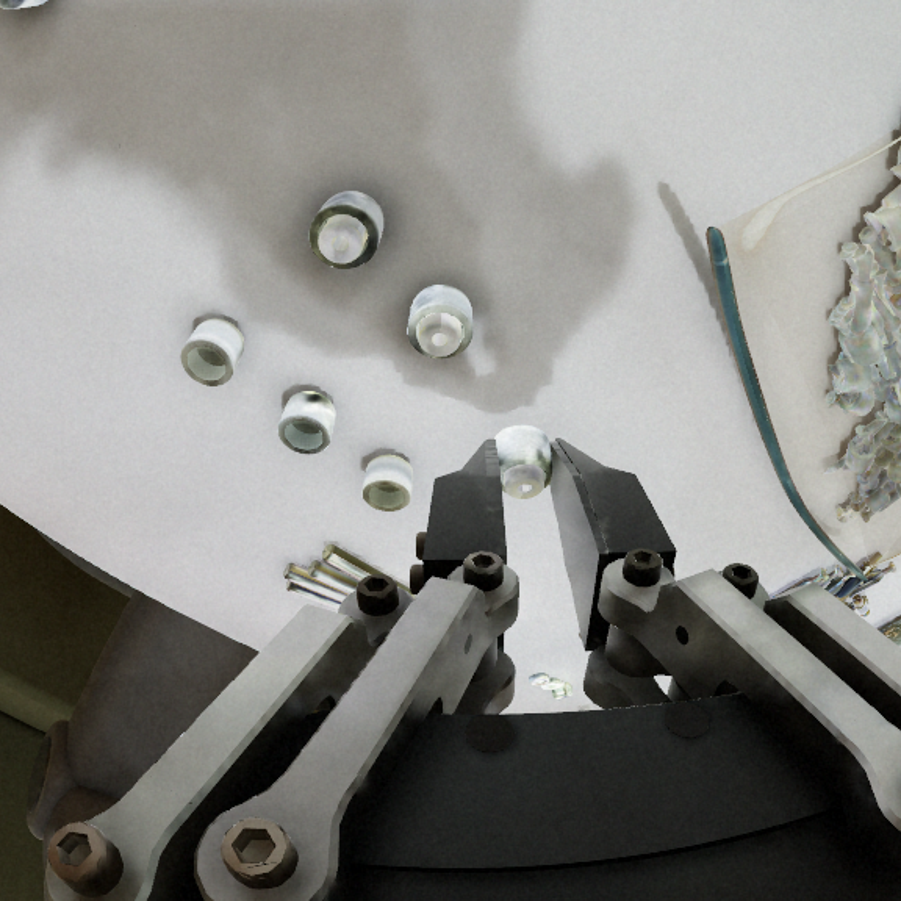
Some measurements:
**Question:** Quick one: lateral offset from the jaws to the short hollow cylinder at column 299, row 423? Use cm. No need to be exact. Use a full sentence.
**Answer:** Taken left-right from the claw, the short hollow cylinder at column 299, row 423 is located 6 centimeters left.

**Question:** Tell me the along-axis distance from the gripper's tips to the short hollow cylinder at column 299, row 423. Use cm. No need to be exact. Use a full sentence.
**Answer:** The short hollow cylinder at column 299, row 423 lies ahead of the gripper tips, along the gripper axis, by 1 centimeter.

